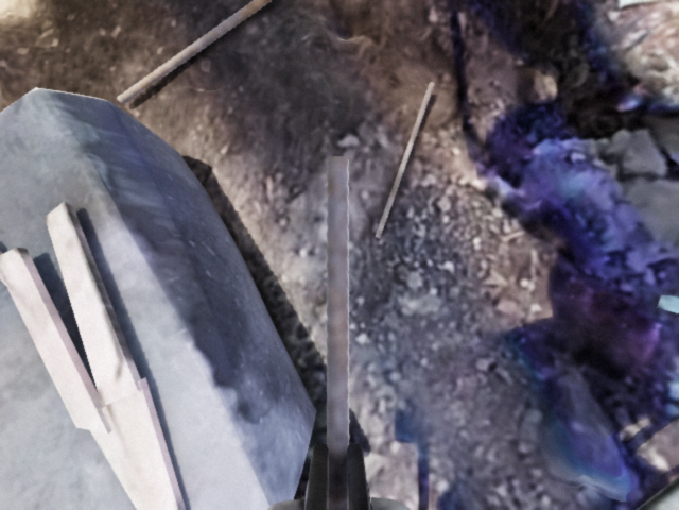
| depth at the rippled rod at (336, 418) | 0.111 m |
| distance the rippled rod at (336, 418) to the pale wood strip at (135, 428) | 0.106 m |
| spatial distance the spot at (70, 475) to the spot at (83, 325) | 0.076 m |
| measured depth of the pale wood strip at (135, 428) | 0.144 m |
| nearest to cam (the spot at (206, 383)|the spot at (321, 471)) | The spot at (321, 471) |
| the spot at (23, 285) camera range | 0.149 m |
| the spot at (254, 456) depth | 0.150 m |
